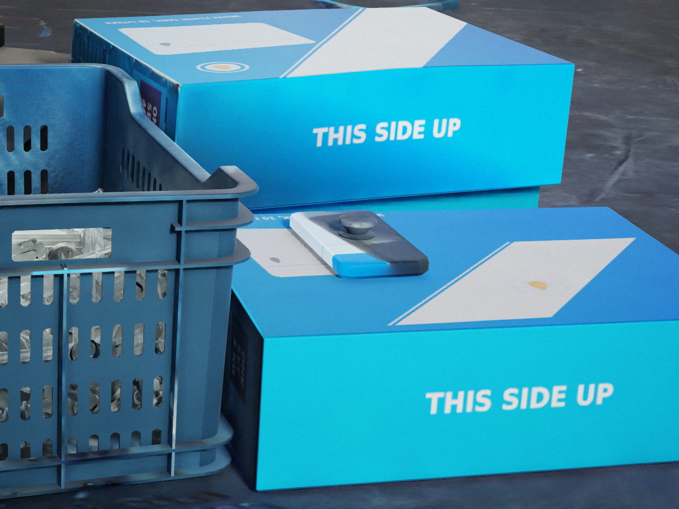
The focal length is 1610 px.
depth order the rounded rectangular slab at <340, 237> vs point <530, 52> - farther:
point <530, 52>
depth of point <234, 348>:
4.8 feet
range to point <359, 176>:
5.7 feet
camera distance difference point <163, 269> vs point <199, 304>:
0.7 feet
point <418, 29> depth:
6.4 feet
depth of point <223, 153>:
5.5 feet
